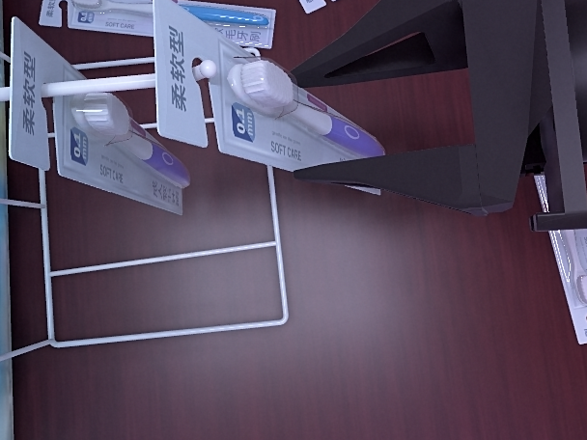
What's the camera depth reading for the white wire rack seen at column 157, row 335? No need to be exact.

About 17 inches.

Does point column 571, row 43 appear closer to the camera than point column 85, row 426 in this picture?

Yes.

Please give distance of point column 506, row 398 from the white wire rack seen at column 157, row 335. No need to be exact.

About 12 inches.

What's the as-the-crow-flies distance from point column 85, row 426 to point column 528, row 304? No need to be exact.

About 16 inches.

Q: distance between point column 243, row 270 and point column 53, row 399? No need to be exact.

About 8 inches.

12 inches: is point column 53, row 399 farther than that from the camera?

Yes.

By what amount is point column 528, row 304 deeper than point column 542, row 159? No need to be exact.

About 10 inches.

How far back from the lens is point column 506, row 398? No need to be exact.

About 17 inches.

